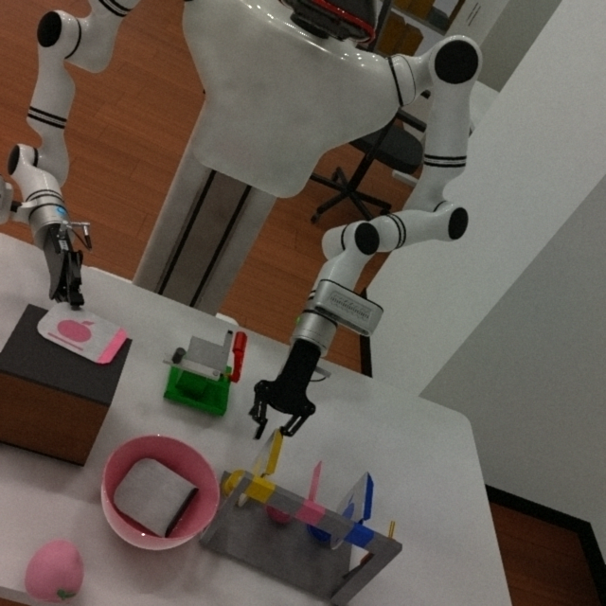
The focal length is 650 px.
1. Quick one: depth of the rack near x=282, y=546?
894 mm
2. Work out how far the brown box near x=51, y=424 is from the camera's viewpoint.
803 mm
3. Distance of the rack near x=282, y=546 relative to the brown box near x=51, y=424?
351 mm
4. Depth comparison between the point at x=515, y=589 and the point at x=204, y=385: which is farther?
the point at x=515, y=589
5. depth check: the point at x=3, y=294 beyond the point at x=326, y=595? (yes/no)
yes
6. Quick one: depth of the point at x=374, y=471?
1095 mm
